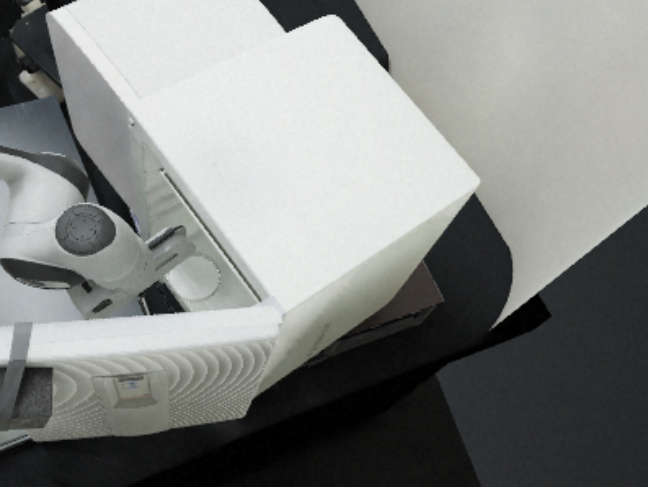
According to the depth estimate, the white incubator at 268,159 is 0.89 meters from the camera.
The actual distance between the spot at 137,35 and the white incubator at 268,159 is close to 0.34 meters.
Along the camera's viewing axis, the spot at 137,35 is 1.06 meters out.
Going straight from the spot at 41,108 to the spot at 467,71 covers 0.91 meters.
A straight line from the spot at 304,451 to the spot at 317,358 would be 0.80 meters long.
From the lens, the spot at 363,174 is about 0.91 meters away.
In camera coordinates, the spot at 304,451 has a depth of 2.08 meters.
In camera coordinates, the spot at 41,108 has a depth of 1.41 meters.
